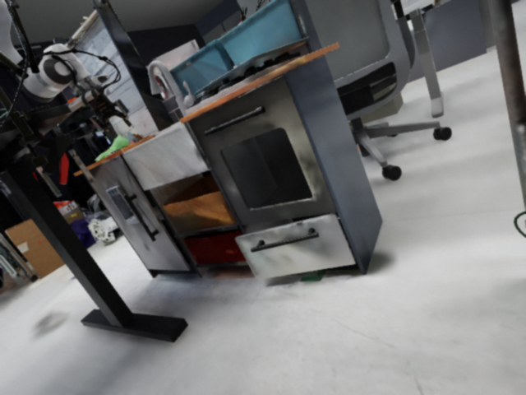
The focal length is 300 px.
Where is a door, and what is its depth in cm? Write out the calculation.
Location: (285, 164)
Opposite edges: (236, 98), (293, 217)
Size in the image = √((293 - 236)² + (217 - 98)²) = 132 px
True size ≈ 35.0 cm
Distance = focal length · true size / size in the image = 300 · 35.0 / 132 = 79.5 cm
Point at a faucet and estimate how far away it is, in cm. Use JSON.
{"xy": [153, 81], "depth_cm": 110.0}
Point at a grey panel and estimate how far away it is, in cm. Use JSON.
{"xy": [303, 243], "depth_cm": 84.9}
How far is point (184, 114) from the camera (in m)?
1.089
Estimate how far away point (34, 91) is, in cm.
103.6
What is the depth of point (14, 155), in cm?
82.5
